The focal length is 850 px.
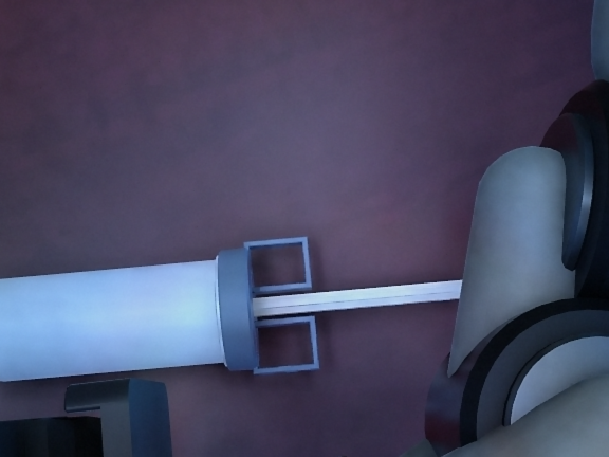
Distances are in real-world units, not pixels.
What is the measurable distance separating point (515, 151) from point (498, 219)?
0.064 feet

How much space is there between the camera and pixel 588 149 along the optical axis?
0.198 m

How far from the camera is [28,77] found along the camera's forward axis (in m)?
0.407

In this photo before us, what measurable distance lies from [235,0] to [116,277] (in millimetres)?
155

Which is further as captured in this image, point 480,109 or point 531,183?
point 480,109

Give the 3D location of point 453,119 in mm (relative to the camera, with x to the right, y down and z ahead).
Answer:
(71, -52, 411)

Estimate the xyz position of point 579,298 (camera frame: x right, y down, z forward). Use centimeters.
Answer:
(6.1, 1.6, 19.0)

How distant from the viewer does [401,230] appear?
40.0cm

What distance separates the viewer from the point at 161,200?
0.398 m

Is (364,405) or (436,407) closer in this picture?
(436,407)

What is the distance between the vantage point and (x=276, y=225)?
0.398 metres

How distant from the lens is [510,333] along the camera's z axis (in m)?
0.187

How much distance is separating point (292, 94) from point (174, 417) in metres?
0.161

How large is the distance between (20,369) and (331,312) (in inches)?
5.42

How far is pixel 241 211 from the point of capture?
39.9 centimetres

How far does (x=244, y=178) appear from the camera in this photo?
0.402 m
